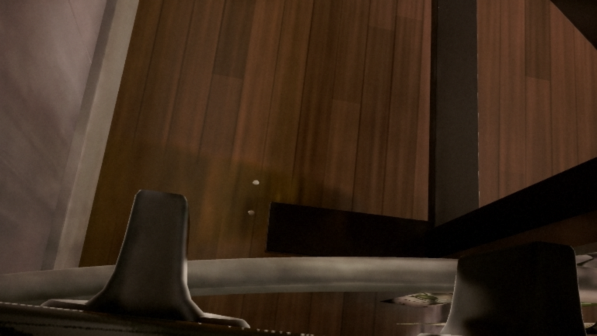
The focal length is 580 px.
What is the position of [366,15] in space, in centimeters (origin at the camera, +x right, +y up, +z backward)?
(13.7, 30.7, -116.3)

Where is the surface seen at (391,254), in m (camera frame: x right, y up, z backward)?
(0.149, -0.139, -0.928)

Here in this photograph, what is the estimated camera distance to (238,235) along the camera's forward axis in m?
0.993

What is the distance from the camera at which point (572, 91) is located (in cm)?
120.5

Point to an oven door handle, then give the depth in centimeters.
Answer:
(281, 281), 20.9 centimeters

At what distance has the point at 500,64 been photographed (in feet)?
3.904

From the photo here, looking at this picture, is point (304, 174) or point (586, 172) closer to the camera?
point (586, 172)

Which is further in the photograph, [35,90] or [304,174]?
[304,174]

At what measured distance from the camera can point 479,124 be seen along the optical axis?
1.142 metres

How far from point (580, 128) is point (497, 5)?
0.309m

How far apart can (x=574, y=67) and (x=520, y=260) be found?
1223 millimetres

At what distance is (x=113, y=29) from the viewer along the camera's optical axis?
89.7 cm

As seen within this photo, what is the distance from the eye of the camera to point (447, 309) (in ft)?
3.363

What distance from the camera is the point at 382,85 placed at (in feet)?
3.691

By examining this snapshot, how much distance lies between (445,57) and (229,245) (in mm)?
502

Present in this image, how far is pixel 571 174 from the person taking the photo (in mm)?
584

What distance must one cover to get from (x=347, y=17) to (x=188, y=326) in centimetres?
112.8

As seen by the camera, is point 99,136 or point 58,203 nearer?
point 58,203
